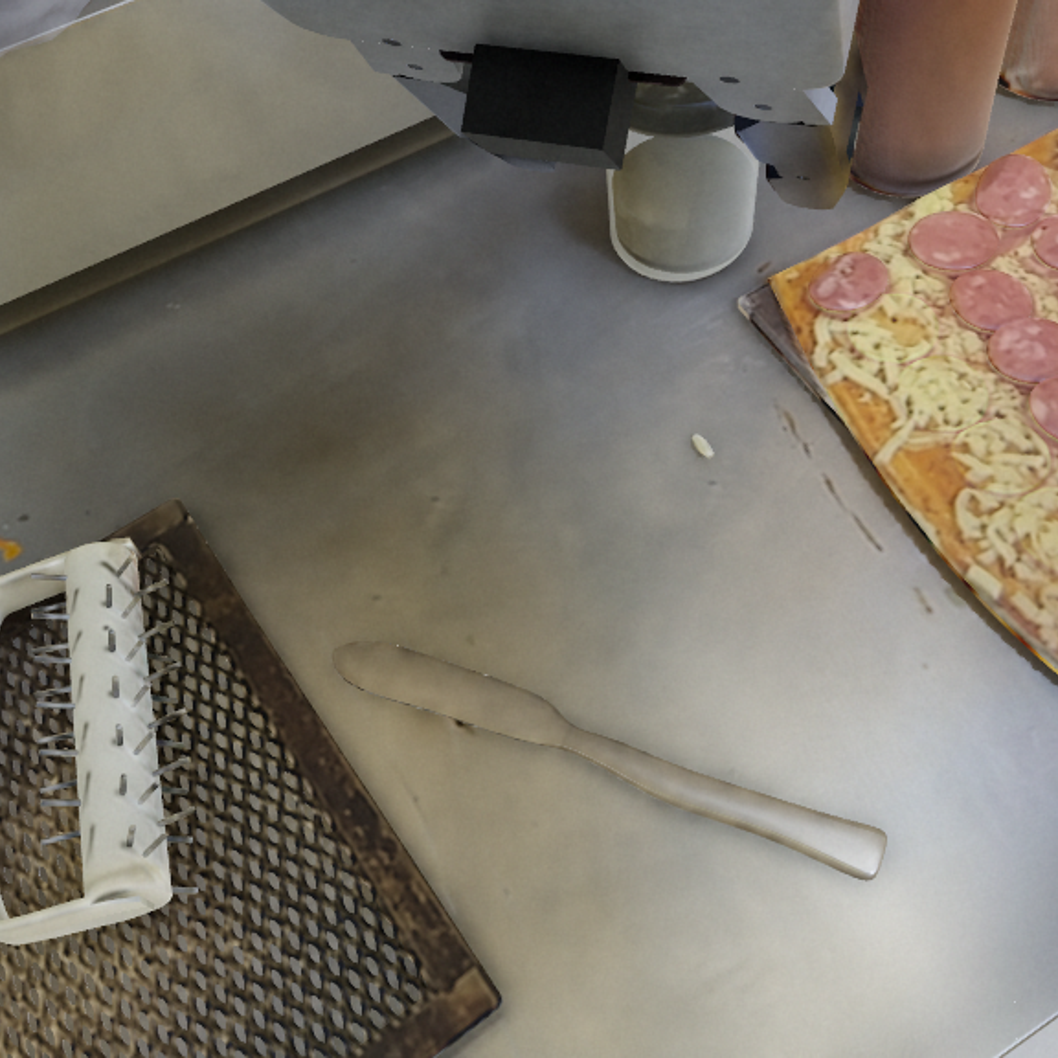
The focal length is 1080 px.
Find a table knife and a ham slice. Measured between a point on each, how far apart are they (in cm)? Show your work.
Table knife: pixel (461, 704), depth: about 39.0 cm
Ham slice: pixel (1033, 360), depth: about 43.2 cm
Difference in the image plane: about 26.0 cm
Depth difference = 43.2 - 39.0 = 4.2 cm
Straight-line distance = sqrt(difference in the image plane^2 + depth difference^2) = sqrt(26.0^2 + 4.2^2) = 26.3 cm
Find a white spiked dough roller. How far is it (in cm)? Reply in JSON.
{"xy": [120, 651], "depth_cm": 37.3}
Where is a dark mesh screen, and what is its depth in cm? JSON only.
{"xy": [267, 678], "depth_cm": 40.0}
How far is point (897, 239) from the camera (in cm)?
48.1
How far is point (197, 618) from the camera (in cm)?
41.8
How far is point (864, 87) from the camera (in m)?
0.371
